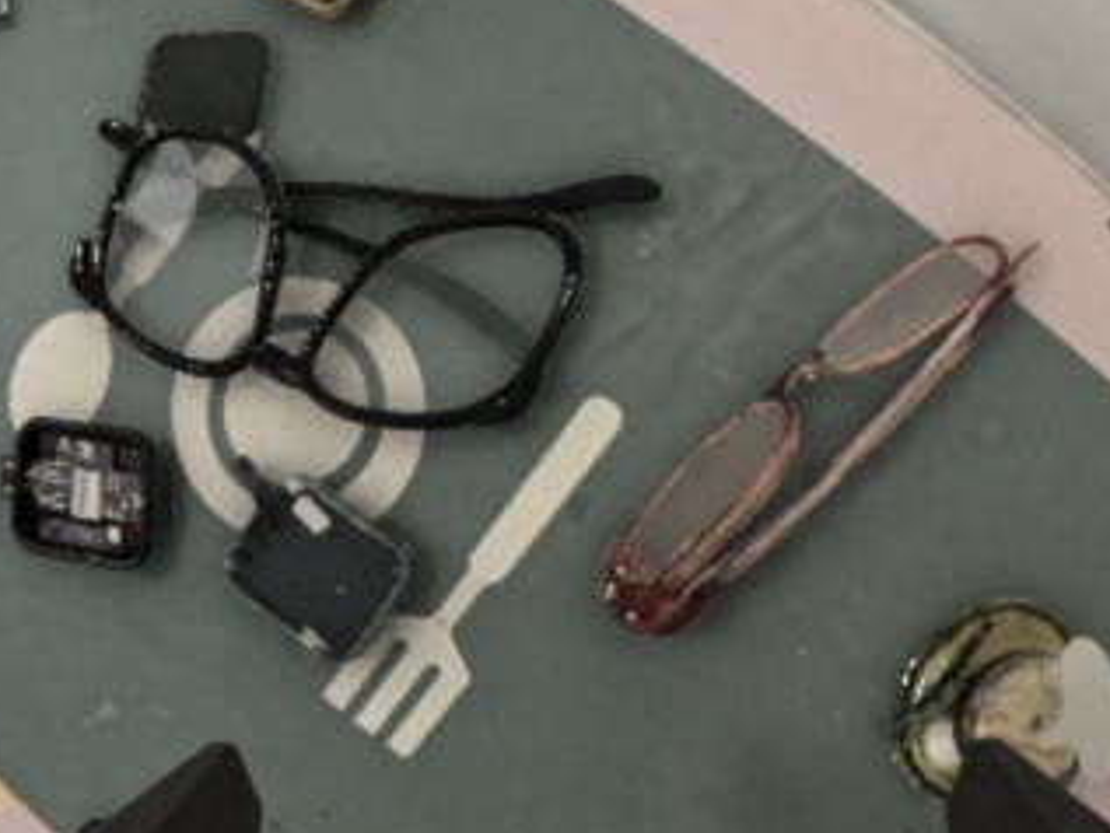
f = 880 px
### From this vantage point, how far off is the pink glasses located at 761,442? Say it as you would aloud.
Two hundred sixteen millimetres

### open gripper how much for the pink glasses located at 761,442? Say it as you would aloud.
Thirty millimetres

### Camera distance of the black glasses located at 414,316? Say it as you would aloud.
Two hundred twenty-four millimetres

